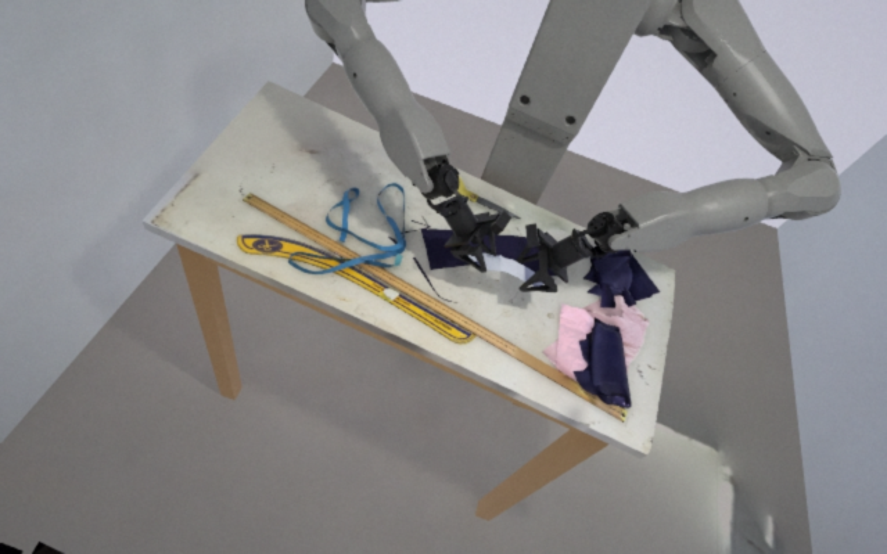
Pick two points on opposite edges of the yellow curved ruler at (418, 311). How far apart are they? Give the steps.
Actual span ≈ 33.5 cm
Endpoints: (343, 268), (469, 341)
Span in pixels = √((469 - 343)² + (341 - 268)²) = 146 px
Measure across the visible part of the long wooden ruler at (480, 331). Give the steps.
Actual span ≈ 68.3 cm
Endpoints: (363, 263), (625, 416)
Span in pixels = √((625 - 363)² + (416 - 263)²) = 303 px
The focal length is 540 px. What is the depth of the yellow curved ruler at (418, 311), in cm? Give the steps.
Distance from the camera = focal length × actual span / span in pixels = 540 × 33.5 / 146 = 123.9 cm
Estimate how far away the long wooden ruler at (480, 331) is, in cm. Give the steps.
Distance from the camera = focal length × actual span / span in pixels = 540 × 68.3 / 303 = 121.7 cm
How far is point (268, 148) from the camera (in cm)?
140.2
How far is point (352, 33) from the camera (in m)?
1.08
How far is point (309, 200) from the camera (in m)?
1.34
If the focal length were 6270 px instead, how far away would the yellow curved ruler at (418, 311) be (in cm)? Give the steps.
Distance from the camera = focal length × actual span / span in pixels = 6270 × 33.5 / 146 = 1438.7 cm
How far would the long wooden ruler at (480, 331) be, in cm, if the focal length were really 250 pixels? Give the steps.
Distance from the camera = focal length × actual span / span in pixels = 250 × 68.3 / 303 = 56.4 cm
